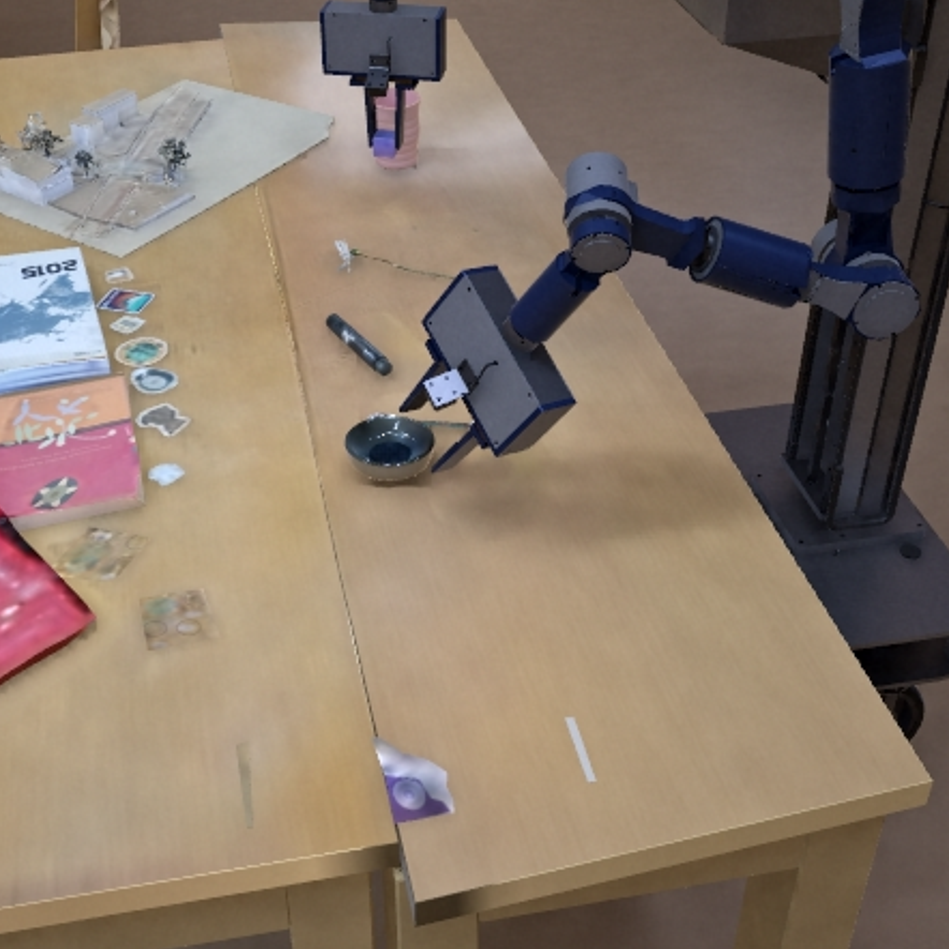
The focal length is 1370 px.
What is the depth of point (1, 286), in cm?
171.1
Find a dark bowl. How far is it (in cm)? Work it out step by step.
Pixel: (385, 458)
Edges: (346, 448), (433, 448)
Size in pixels = 433 - 346 = 87 px
True size ≈ 9.0 cm
Depth = focal length * true size / size in pixels = 1370 * 9.0 / 87 = 141.7 cm
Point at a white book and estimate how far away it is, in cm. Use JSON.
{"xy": [35, 331], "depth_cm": 162.2}
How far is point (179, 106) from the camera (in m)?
2.219
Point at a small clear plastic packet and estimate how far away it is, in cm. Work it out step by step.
Pixel: (181, 610)
Edges: (144, 624), (212, 612)
Size in pixels = sqrt((212 - 144)^2 + (624 - 612)^2) = 69 px
True size ≈ 6.2 cm
Depth = focal length * true size / size in pixels = 1370 * 6.2 / 69 = 123.1 cm
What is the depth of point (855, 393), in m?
1.743
